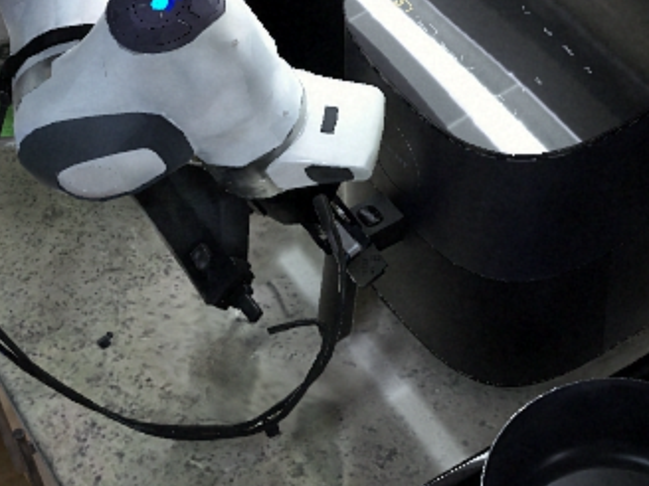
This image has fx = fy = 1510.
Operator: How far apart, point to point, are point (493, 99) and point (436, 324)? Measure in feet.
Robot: 0.8
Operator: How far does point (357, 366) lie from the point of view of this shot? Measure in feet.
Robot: 4.2
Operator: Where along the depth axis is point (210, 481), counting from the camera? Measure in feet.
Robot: 4.0
